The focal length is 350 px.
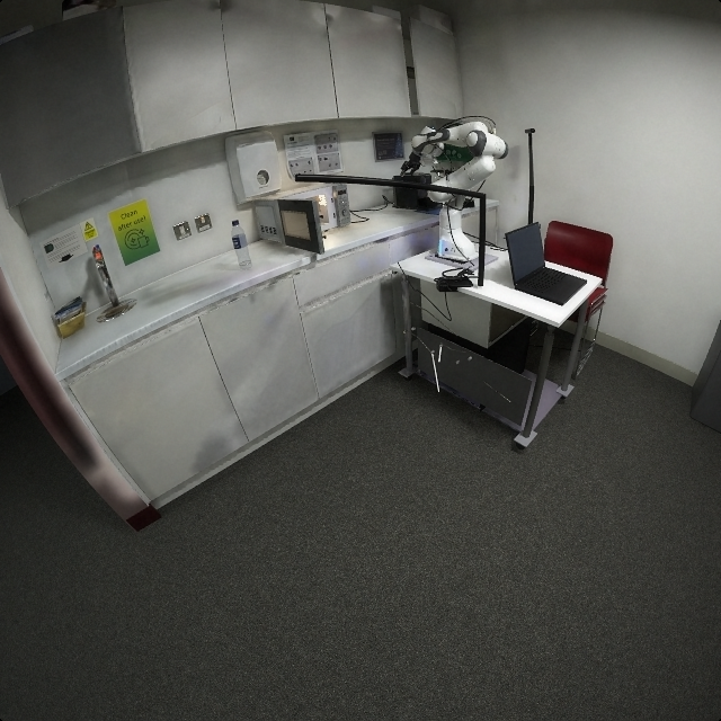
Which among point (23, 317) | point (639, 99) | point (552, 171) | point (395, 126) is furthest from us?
point (395, 126)

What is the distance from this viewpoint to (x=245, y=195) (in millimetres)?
1613

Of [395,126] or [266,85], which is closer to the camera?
[266,85]

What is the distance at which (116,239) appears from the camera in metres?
1.344

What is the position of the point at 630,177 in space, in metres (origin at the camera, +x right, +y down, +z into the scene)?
(1.681, -1.141, 1.514)

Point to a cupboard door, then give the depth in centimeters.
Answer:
(268, 336), 152.2 centimeters

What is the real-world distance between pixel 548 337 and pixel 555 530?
0.808m

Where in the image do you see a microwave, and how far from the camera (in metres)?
[311,213], 1.362 metres

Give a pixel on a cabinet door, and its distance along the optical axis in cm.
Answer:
(180, 398), 132.9 cm

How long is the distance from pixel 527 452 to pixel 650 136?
2026 mm

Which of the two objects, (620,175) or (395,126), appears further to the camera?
(395,126)

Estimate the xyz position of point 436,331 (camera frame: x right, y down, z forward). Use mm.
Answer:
(391, -148, 1768)

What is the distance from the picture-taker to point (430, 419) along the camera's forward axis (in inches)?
72.65

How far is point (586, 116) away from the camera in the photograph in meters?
1.516

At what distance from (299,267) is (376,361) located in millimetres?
818

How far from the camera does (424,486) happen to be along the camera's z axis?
1.501 meters

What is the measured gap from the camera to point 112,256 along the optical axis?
136.1 centimetres

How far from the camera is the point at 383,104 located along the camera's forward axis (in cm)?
170.4

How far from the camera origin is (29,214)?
98.4cm

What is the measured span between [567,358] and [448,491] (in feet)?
4.484
